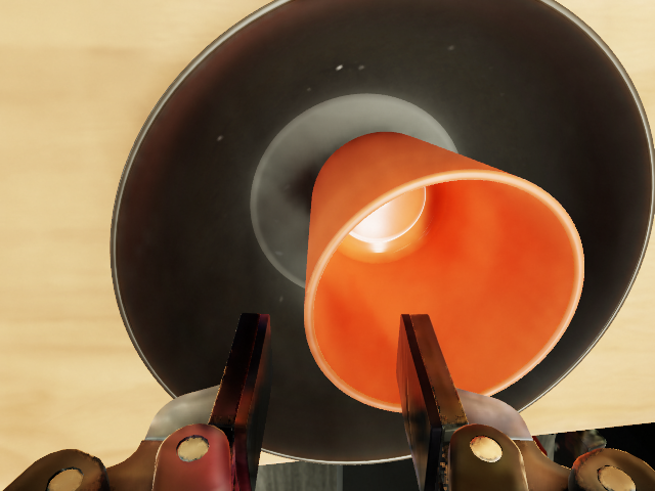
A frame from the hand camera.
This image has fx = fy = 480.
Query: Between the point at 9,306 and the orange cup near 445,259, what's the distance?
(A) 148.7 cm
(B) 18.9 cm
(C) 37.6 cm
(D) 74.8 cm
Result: B
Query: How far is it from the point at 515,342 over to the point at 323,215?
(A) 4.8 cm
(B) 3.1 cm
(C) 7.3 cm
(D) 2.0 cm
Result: C
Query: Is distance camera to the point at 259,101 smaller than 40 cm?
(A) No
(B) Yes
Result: B
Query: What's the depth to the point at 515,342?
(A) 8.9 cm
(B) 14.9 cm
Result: B
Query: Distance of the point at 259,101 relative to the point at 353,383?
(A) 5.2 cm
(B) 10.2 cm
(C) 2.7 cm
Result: B
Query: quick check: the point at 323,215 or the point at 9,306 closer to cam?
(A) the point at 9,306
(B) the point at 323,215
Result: B
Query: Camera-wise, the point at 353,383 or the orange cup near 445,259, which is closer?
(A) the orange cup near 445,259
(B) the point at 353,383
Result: B
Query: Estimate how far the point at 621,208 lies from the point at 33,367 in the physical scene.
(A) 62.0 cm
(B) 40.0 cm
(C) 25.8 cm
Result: C
